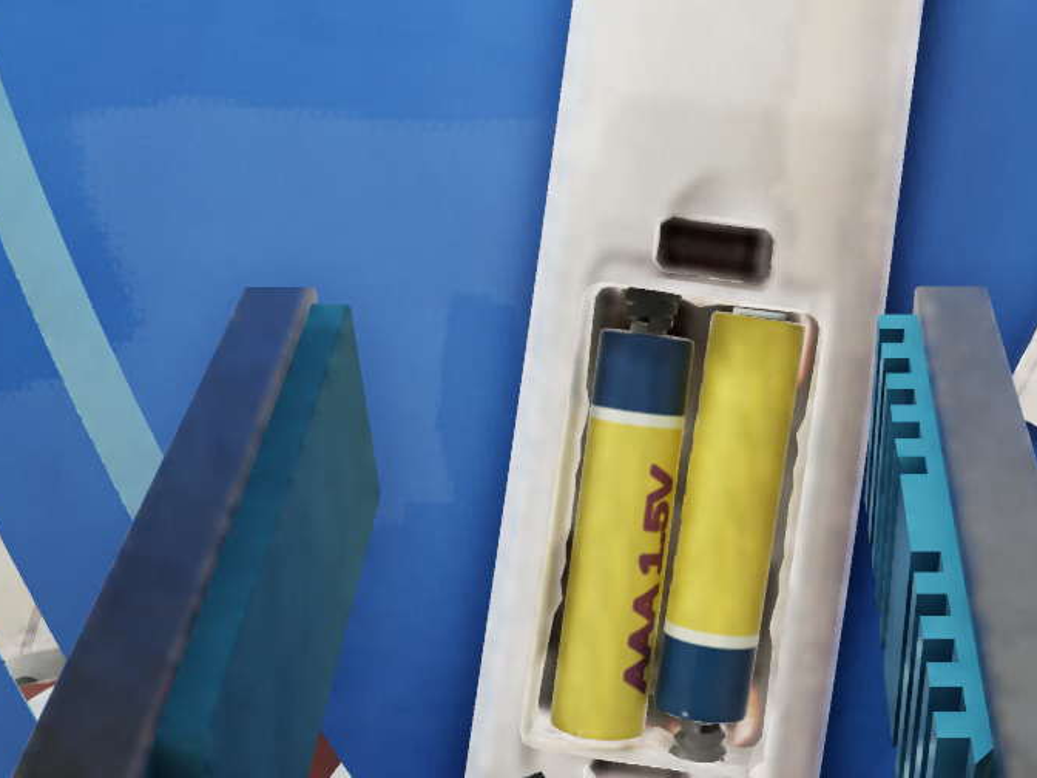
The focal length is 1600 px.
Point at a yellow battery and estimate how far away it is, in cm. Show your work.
Position in the image: (633, 403)
Endpoints: (594, 740), (648, 330)
Span in the image = √((648 − 594)² + (740 − 330)²) = 414 px
Physical span ≈ 4.4 cm
Depth = focal length × physical span / span in the image = 1600 × 4.4 / 414 = 17.0 cm
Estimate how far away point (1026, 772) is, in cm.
9.2
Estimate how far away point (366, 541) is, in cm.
13.8
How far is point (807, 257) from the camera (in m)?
0.167
